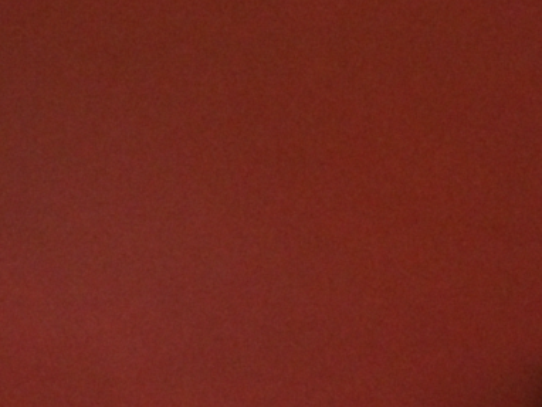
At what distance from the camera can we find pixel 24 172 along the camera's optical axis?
0.209 feet

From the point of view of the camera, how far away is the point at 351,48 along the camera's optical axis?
6.2 centimetres

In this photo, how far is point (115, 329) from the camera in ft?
0.222

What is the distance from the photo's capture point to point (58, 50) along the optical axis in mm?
61

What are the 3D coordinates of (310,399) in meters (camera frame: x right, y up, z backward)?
(0.003, -0.014, -0.071)

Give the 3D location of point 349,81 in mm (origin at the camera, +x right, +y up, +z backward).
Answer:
(5, 8, -63)

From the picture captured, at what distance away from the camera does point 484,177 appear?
0.066 meters

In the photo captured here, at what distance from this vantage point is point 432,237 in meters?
0.067

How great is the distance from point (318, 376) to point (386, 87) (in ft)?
0.069

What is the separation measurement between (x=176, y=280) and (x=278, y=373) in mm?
10

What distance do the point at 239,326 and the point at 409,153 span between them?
17mm

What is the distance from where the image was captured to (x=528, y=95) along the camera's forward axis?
64mm

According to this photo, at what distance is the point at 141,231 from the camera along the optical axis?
65 mm

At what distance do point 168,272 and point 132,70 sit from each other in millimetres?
14

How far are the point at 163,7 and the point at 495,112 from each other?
0.022m

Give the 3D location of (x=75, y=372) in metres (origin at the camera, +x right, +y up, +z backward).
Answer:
(-0.014, -0.012, -0.069)

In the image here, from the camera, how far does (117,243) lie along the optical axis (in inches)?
2.58
